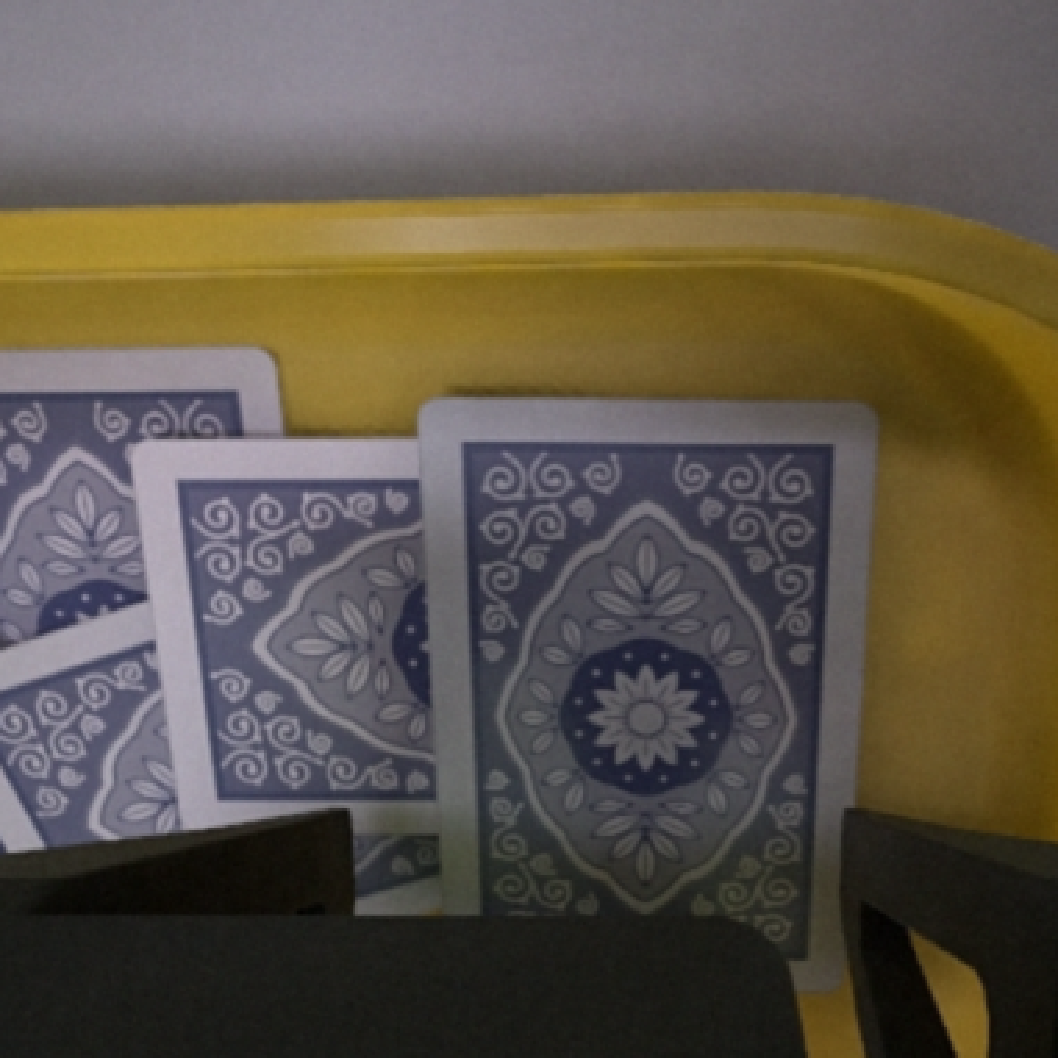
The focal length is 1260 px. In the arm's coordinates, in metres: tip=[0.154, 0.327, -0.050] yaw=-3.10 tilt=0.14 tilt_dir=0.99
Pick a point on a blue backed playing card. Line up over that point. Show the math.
Blue backed playing card: pixel (245, 634)
Going straight down, the gripper lands at: (605, 819)
Gap right in the image ≈ -0.048 m
Gap up in the image ≈ 0.026 m
Image right, in the arm's axes = (cos(yaw), sin(yaw)) = (cos(-3.10), sin(-3.10)) = (-0.999, -0.042)
Image up, in the arm's axes = (-sin(yaw), cos(yaw)) = (0.042, -0.999)
Move = gap right × image right + gap up × image up = -0.048 × (-0.999, -0.042) + 0.026 × (0.042, -0.999) = (0.049, -0.024) m
Goal = tip + move = (0.154, 0.327) + (0.049, -0.024) = (0.203, 0.303) m
Length of the move = √(0.049² + (-0.024)²) = 0.055 m
Lined up already (within 0.02 m)? 0.055 ≥ 0.02, so no
